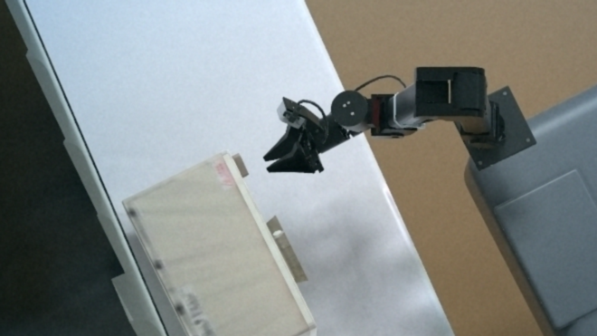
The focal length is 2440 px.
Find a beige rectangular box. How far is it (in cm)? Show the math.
Position in the image: (219, 256)
Edge pixels: (166, 295), (285, 235)
Size in pixels = sqrt((285 - 166)**2 + (295 - 235)**2) = 133 px
Physical size ~ 23.7 cm
Depth = focal length * physical size / size in pixels = 2440 * 23.7 / 133 = 434.8 cm
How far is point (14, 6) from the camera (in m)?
2.911
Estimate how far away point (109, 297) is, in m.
5.243
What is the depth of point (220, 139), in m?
4.557
